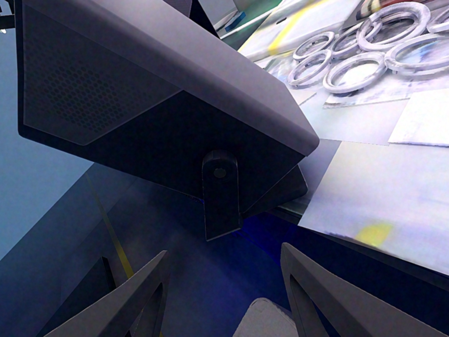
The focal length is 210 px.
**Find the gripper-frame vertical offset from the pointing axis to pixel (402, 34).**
0.160 m up

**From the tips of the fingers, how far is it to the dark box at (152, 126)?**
0.112 m

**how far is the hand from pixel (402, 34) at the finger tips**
0.398 m

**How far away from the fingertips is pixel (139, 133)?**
0.118 m

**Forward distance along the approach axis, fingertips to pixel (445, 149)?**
0.095 m

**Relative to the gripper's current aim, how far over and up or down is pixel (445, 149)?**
0.205 m to the right / 0.032 m up

